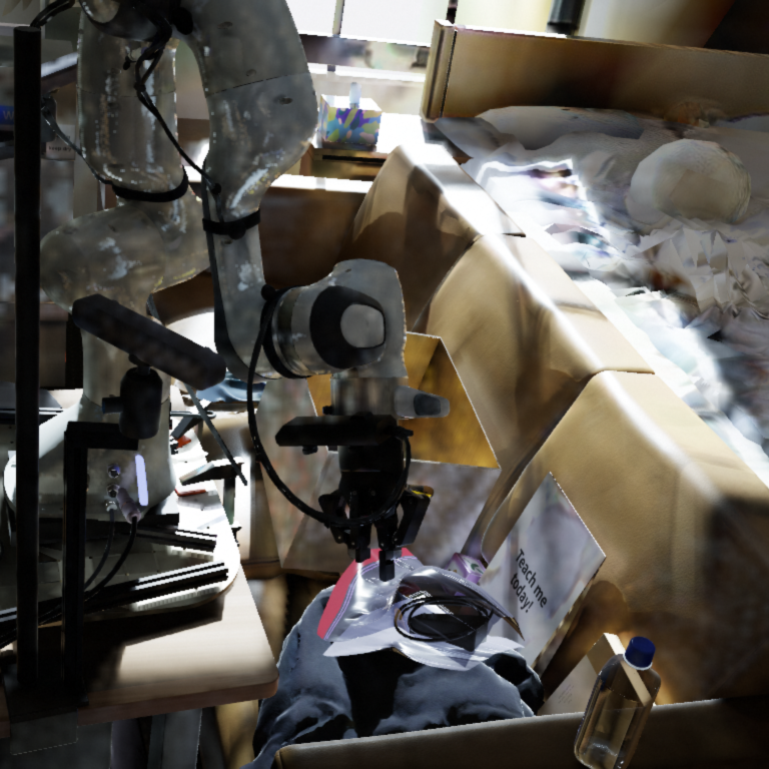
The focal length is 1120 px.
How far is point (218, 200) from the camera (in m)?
1.164
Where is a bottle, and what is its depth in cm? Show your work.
Pixel: (611, 709)
Opposite edges: (587, 701), (644, 724)
Size in the image = sqrt((644 - 587)^2 + (724 - 701)^2) = 61 px
True size ≈ 6.6 cm
Distance from the camera = focal length * true size / size in the image = 1120 * 6.6 / 61 = 121.2 cm
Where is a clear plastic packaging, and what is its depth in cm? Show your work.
Pixel: (354, 611)
Opposite edges: (329, 597), (514, 618)
Size in the image = sqrt((514 - 329)^2 + (618 - 597)^2) = 186 px
True size ≈ 19.9 cm
Distance from the camera = focal length * true size / size in the image = 1120 * 19.9 / 186 = 119.8 cm
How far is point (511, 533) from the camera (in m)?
1.832
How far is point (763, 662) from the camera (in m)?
1.439
